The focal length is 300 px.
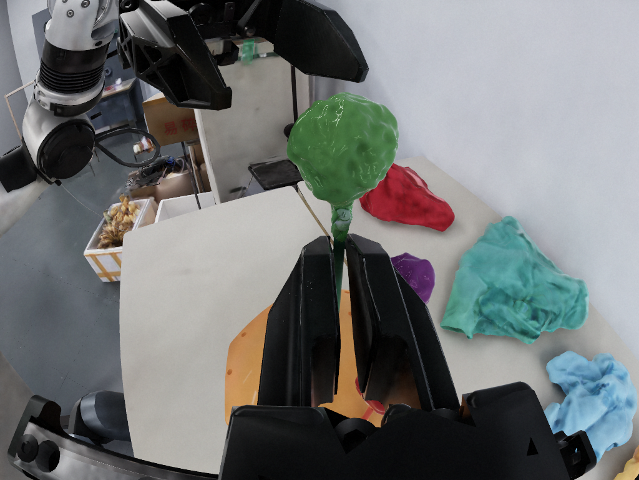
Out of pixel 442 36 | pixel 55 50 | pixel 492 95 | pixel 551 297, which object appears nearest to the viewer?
pixel 55 50

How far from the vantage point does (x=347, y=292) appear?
233mm

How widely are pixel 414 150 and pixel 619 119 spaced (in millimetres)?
614

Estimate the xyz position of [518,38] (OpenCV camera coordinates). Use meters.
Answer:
(0.410, -0.415, 0.424)

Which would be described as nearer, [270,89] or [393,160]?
[393,160]

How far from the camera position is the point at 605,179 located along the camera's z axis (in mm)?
365

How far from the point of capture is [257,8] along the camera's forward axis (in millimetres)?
110

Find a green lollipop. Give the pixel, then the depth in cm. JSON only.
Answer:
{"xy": [367, 136], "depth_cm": 5.8}

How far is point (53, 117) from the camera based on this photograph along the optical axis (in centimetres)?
16.8

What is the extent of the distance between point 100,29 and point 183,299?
409mm

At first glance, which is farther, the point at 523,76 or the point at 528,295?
the point at 523,76

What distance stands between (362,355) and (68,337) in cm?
178.9

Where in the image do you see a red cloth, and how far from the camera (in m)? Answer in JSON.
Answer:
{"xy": [402, 190], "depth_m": 0.581}

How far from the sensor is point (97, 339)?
45.89 inches

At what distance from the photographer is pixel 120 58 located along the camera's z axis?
0.094m

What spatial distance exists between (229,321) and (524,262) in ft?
1.649

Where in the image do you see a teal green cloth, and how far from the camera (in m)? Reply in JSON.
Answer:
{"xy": [508, 304], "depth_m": 0.391}

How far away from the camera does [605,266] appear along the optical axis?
0.399 meters

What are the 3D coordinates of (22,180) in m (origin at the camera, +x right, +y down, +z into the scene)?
(-0.271, -0.054, 0.174)

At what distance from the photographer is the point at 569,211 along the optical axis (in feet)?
1.510
